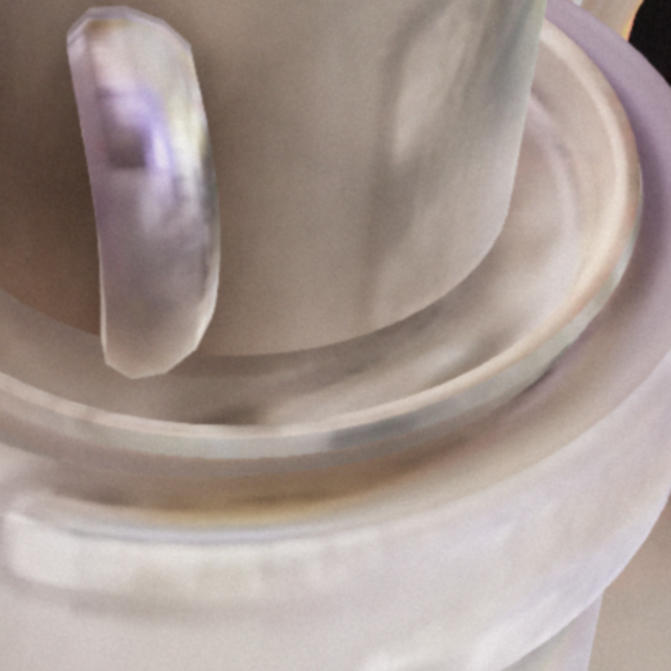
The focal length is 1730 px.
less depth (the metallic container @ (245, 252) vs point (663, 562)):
The metallic container @ (245, 252)
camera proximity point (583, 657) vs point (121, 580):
Point (121, 580)
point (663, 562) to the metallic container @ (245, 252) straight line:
8.3 in
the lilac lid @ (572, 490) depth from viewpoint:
7.3 in
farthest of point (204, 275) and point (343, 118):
Point (343, 118)
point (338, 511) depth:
6.9 in
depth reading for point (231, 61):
6.2 in
